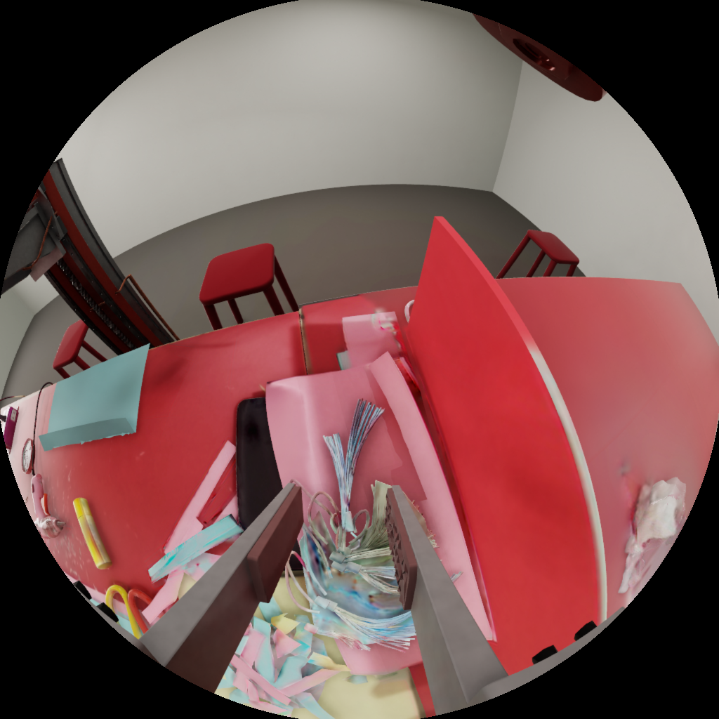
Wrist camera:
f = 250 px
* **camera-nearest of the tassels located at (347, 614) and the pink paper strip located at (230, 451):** The tassels
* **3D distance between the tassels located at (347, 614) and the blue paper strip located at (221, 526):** 12.8 centimeters
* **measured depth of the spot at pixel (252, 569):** 4.5 centimeters
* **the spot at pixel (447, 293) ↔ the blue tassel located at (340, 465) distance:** 15.4 centimeters
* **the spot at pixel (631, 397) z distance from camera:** 23.0 centimeters
